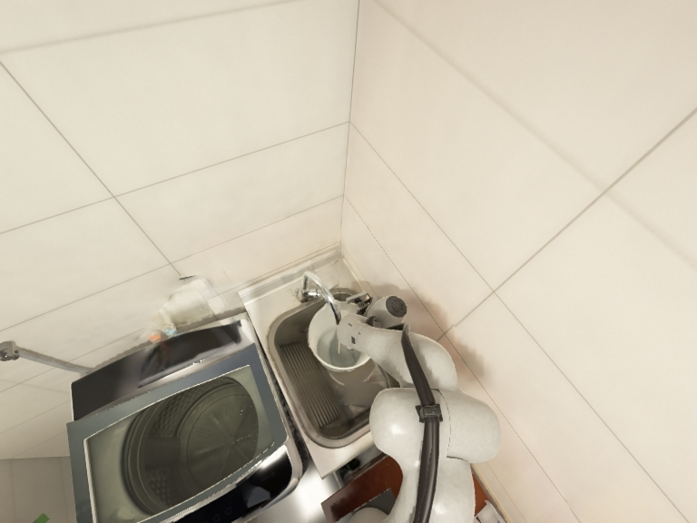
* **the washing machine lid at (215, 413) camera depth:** 106 cm
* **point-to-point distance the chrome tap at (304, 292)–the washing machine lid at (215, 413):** 50 cm
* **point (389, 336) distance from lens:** 71 cm
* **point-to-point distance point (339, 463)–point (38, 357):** 98 cm
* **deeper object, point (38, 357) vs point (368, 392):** Point (368, 392)
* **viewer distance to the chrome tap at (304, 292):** 126 cm
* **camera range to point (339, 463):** 107 cm
